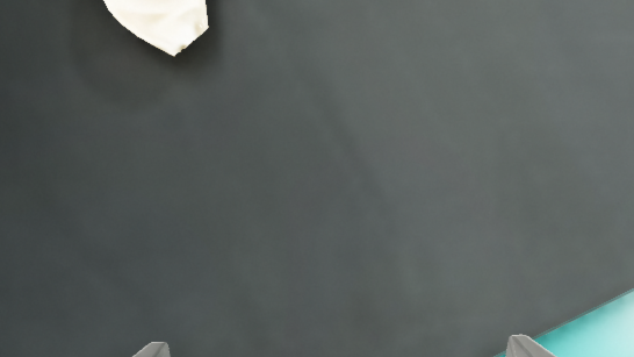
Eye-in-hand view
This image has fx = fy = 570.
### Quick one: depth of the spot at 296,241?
About 14.8 cm

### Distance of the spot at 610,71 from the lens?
About 15.3 cm

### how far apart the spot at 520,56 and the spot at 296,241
About 7.8 cm

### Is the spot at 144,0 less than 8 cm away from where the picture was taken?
No

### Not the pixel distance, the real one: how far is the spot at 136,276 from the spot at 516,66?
About 11.5 cm

